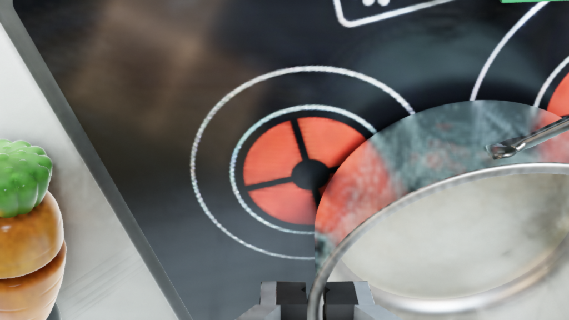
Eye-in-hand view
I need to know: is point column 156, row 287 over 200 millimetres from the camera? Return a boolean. True
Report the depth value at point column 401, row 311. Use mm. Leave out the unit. 241
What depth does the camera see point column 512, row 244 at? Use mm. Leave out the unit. 227
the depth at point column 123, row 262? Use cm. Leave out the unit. 24.2
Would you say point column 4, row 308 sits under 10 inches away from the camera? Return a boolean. True
